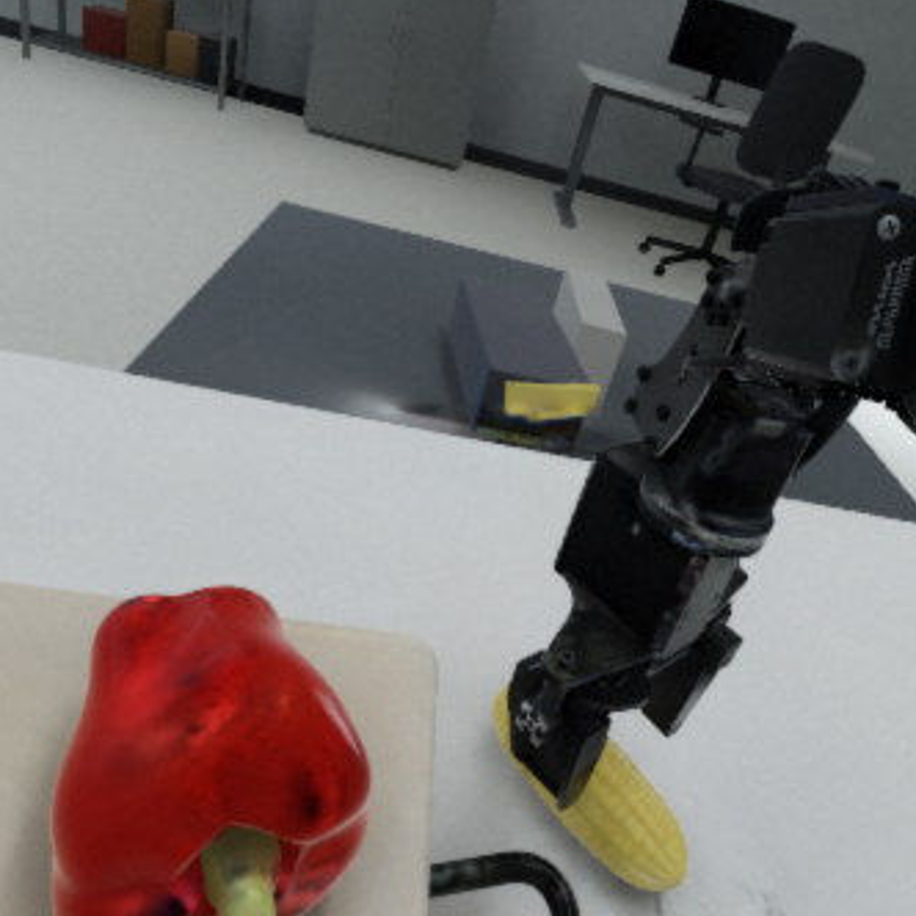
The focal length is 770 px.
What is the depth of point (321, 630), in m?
0.20
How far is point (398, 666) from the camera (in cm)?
19.8
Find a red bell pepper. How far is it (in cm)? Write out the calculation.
Position in the image: (166, 749)
Edge pixels: (64, 759), (369, 806)
Span in pixels = sqrt((369 - 64)^2 + (806 - 759)^2) = 309 px
Physical span ≈ 4.8 cm
Depth = focal length * physical span / span in pixels = 770 * 4.8 / 309 = 12.0 cm
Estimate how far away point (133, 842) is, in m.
0.11
